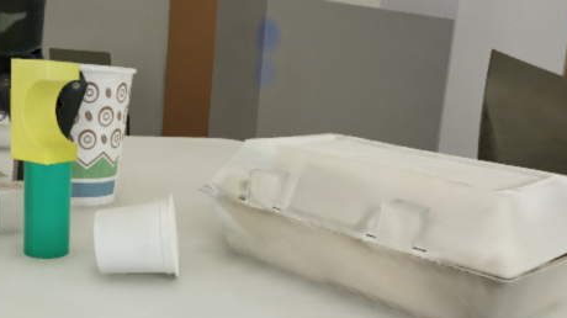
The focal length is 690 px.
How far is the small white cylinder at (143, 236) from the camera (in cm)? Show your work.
Real size: about 4.7 cm
Edge pixels: (93, 240), (175, 235)
Size in the image = sqrt((175 - 93)^2 + (240 - 235)^2) = 82 px
Depth = focal length * real size / size in the image = 690 * 4.7 / 82 = 39.5 cm
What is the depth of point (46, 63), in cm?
39.9
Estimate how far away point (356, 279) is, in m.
0.40
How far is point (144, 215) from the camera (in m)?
0.40
